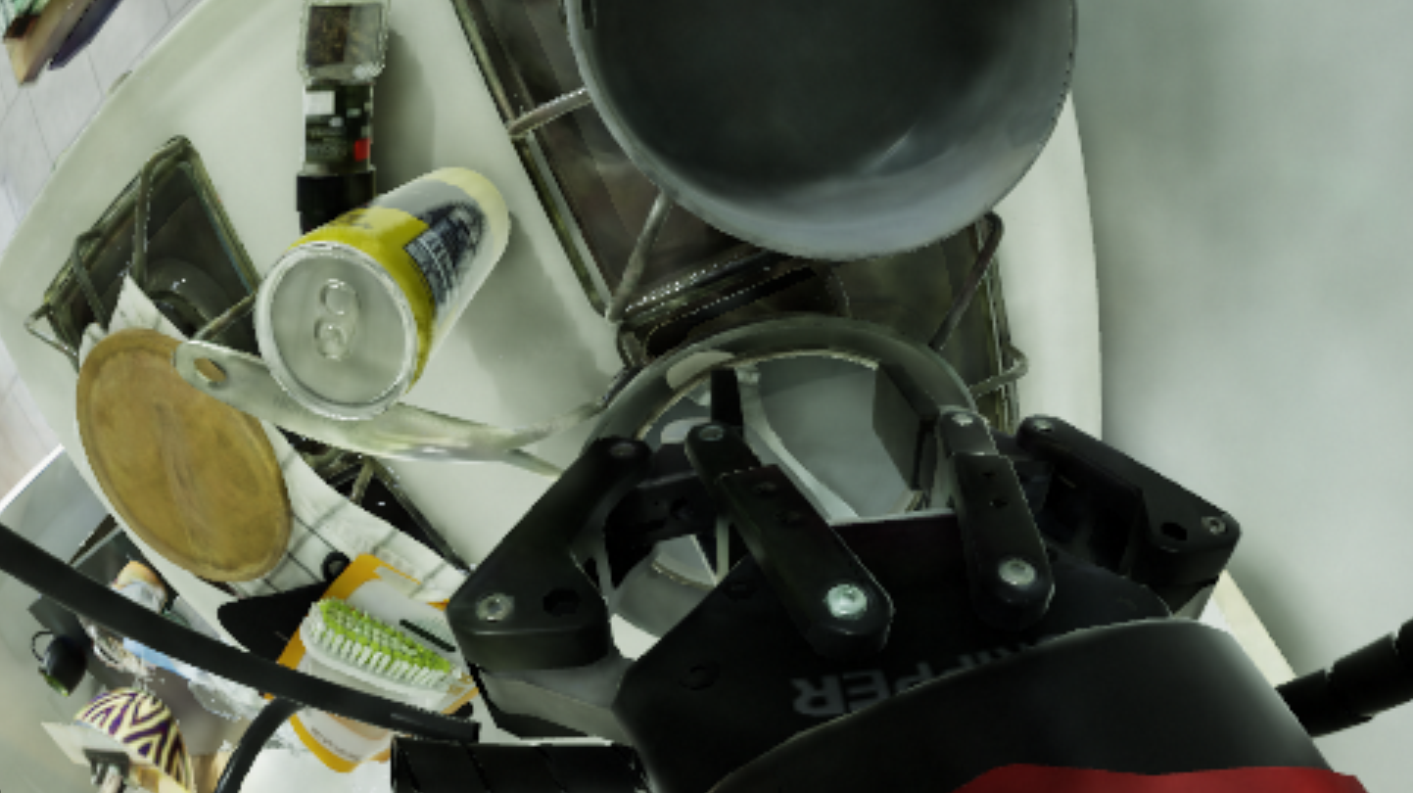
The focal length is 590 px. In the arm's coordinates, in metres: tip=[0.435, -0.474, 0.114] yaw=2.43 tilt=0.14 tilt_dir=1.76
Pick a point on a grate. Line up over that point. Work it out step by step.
Grate: pixel (618, 303)
Where the gripper would land: (761, 323)
Offset right in the picture: about -0.054 m
Offset up in the picture: about -0.006 m, after correcting for the viewing angle (in raw pixels, the point is above the landing spot)
Picture right, in the arm's axes = (cos(yaw), sin(yaw)) = (cos(2.43), sin(2.43)) = (-0.757, 0.653)
Picture up, in the arm's axes = (-sin(yaw), cos(yaw)) = (-0.653, -0.757)
Move = offset right * picture right + offset up * picture up = -0.054 * (-0.757, 0.653) + (-0.006) * (-0.653, -0.757) = (0.045, -0.031) m
New position = tip + move = (0.435, -0.474) + (0.045, -0.031) = (0.480, -0.505) m
Length of the move = sqrt(0.045^2 + (-0.031)^2) = 0.055 m
Lined up to begin with (within 0.02 m)? 0.055 >= 0.02, so no
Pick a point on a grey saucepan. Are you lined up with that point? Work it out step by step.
Grey saucepan: pixel (859, 4)
Where the gripper would land: (761, 323)
Offset right in the picture: about 0.051 m
Offset up in the picture: about 0.127 m
Picture right, in the arm's axes = (cos(yaw), sin(yaw)) = (cos(2.43), sin(2.43)) = (-0.757, 0.653)
Picture up, in the arm's axes = (-sin(yaw), cos(yaw)) = (-0.653, -0.757)
Move = offset right * picture right + offset up * picture up = 0.051 * (-0.757, 0.653) + 0.127 * (-0.653, -0.757) = (-0.122, -0.063) m
New position = tip + move = (0.435, -0.474) + (-0.122, -0.063) = (0.313, -0.537) m
Length of the move = sqrt((-0.122)^2 + (-0.063)^2) = 0.137 m
Lined up (within 0.02 m)? 0.137 >= 0.02, so no
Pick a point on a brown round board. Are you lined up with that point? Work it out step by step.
Brown round board: pixel (201, 518)
Where the gripper would land: (761, 323)
Offset right in the picture: about -0.338 m
Offset up in the picture: about -0.115 m
Picture right, in the arm's axes = (cos(yaw), sin(yaw)) = (cos(2.43), sin(2.43)) = (-0.757, 0.653)
Picture up, in the arm's axes = (-sin(yaw), cos(yaw)) = (-0.653, -0.757)
Move = offset right * picture right + offset up * picture up = -0.338 * (-0.757, 0.653) + (-0.115) * (-0.653, -0.757) = (0.331, -0.134) m
New position = tip + move = (0.435, -0.474) + (0.331, -0.134) = (0.766, -0.608) m
Length of the move = sqrt(0.331^2 + (-0.134)^2) = 0.357 m
Lined up (within 0.02 m)? 0.357 >= 0.02, so no
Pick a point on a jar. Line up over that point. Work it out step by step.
Jar: pixel (351, 69)
Where the gripper would land: (761, 323)
Offset right in the picture: about -0.166 m
Offset up in the picture: about 0.112 m
Picture right, in the arm's axes = (cos(yaw), sin(yaw)) = (cos(2.43), sin(2.43)) = (-0.757, 0.653)
Picture up, in the arm's axes = (-sin(yaw), cos(yaw)) = (-0.653, -0.757)
Move = offset right * picture right + offset up * picture up = -0.166 * (-0.757, 0.653) + 0.112 * (-0.653, -0.757) = (0.053, -0.193) m
New position = tip + move = (0.435, -0.474) + (0.053, -0.193) = (0.488, -0.667) m
Length of the move = sqrt(0.053^2 + (-0.193)^2) = 0.200 m
Lined up to begin with (within 0.02 m)? 0.200 >= 0.02, so no
